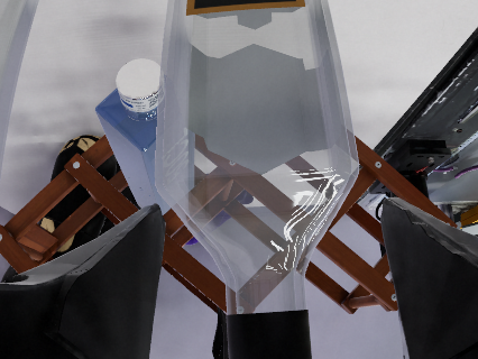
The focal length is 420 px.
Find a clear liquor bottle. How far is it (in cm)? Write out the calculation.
Pixel: (229, 99)
Endpoints: (155, 135), (354, 135)
Size in pixels = 354 - 155 = 199 px
Actual size ~ 6.4 cm
Distance = focal length * actual size / size in pixels = 420 * 6.4 / 199 = 13.5 cm
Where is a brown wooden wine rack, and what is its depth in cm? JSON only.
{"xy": [16, 242], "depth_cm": 33.9}
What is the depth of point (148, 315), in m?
0.131
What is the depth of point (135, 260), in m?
0.120
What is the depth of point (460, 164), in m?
0.695
